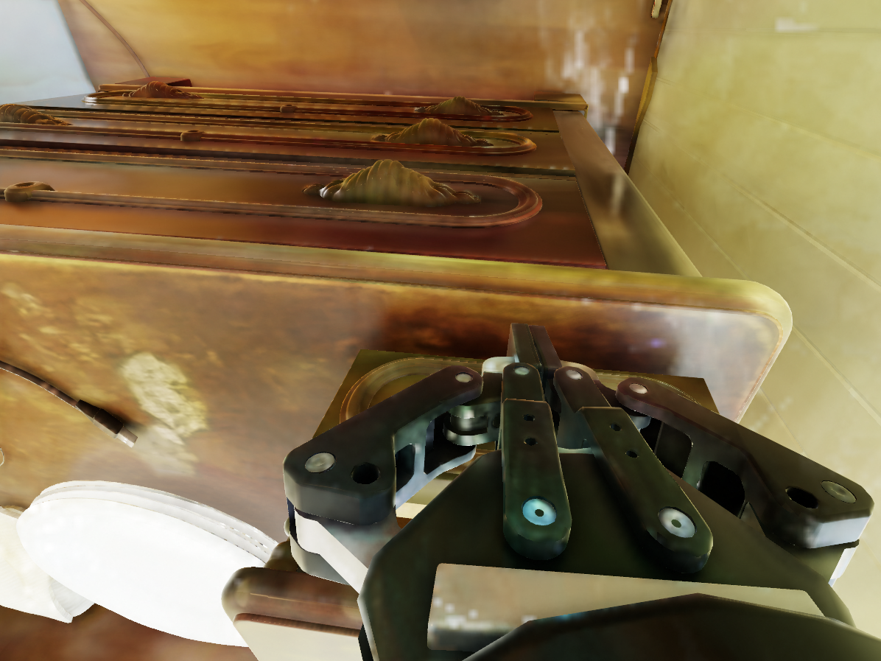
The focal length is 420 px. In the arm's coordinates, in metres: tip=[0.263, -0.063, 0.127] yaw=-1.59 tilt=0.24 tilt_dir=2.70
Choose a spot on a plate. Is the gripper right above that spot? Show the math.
Plate: pixel (163, 567)
Going straight down, the gripper lands at: (525, 288)
Error right in the image ≈ -0.292 m
Error up in the image ≈ -0.339 m
Image right, in the arm's axes = (cos(yaw), sin(yaw)) = (cos(-1.59), sin(-1.59)) = (-0.019, -1.000)
Image up, in the arm's axes = (-sin(yaw), cos(yaw)) = (1.000, -0.019)
Move = error right × image right + error up × image up = -0.292 × (-0.019, -1.000) + (-0.339) × (1.000, -0.019) = (-0.333, 0.298) m
Target = tip + move = (0.263, -0.063) + (-0.333, 0.298) = (-0.070, 0.235) m
Length of the move = √((-0.333)² + 0.298²) = 0.447 m
Lined up (within 0.02 m)? 0.447 ≥ 0.02, so no
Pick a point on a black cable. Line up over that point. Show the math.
Black cable: pixel (106, 419)
Going straight down, the gripper lands at: (525, 288)
Error right in the image ≈ -0.280 m
Error up in the image ≈ -0.147 m
Image right, in the arm's axes = (cos(yaw), sin(yaw)) = (cos(-1.59), sin(-1.59)) = (-0.019, -1.000)
Image up, in the arm's axes = (-sin(yaw), cos(yaw)) = (1.000, -0.019)
Move = error right × image right + error up × image up = -0.280 × (-0.019, -1.000) + (-0.147) × (1.000, -0.019) = (-0.142, 0.283) m
Target = tip + move = (0.263, -0.063) + (-0.142, 0.283) = (0.121, 0.220) m
Length of the move = √((-0.142)² + 0.283²) = 0.317 m
Already lined up (within 0.02 m)? 0.317 ≥ 0.02, so no
